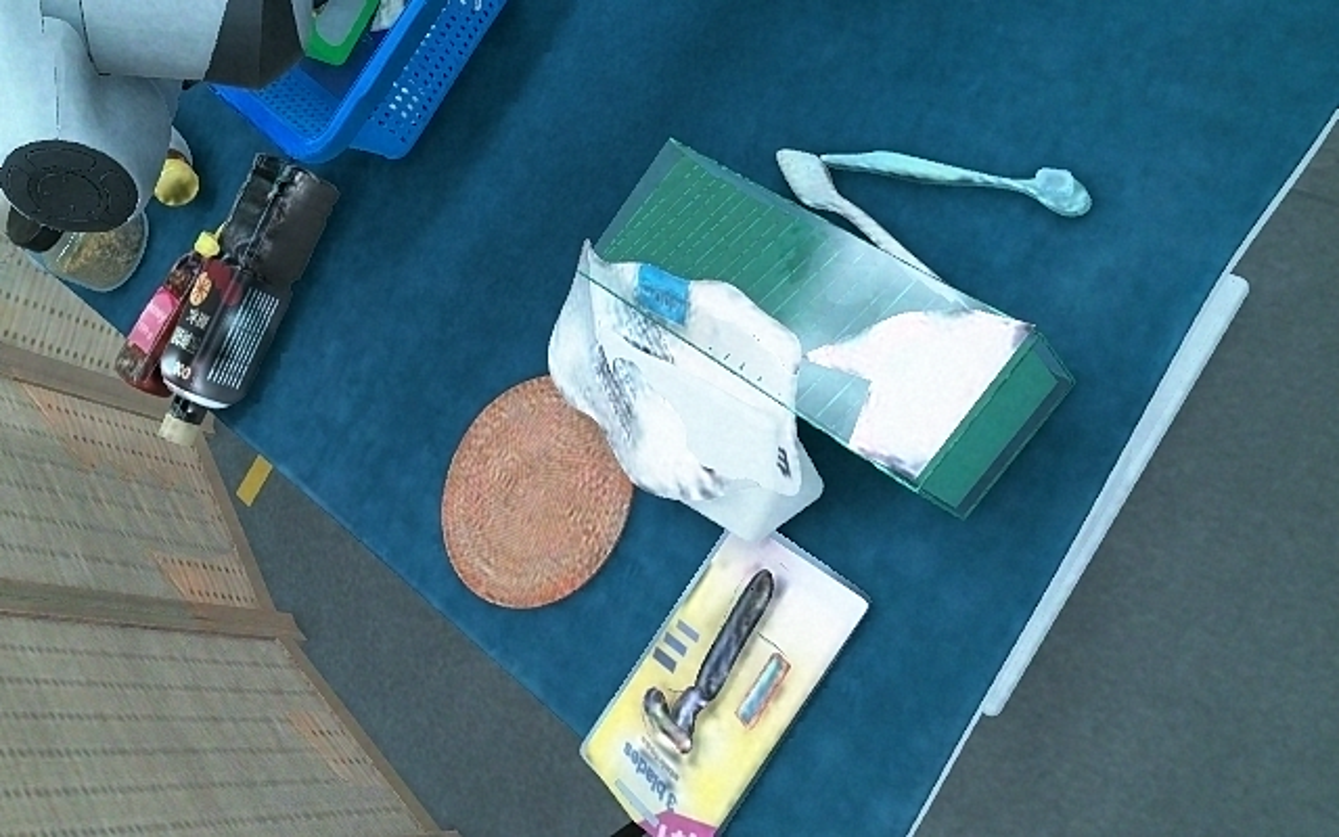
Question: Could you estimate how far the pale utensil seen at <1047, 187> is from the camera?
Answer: 0.619 m

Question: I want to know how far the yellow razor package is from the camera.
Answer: 0.642 m

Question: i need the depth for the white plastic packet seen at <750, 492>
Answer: 0.629 m

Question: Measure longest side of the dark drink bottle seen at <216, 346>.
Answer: 0.224 m

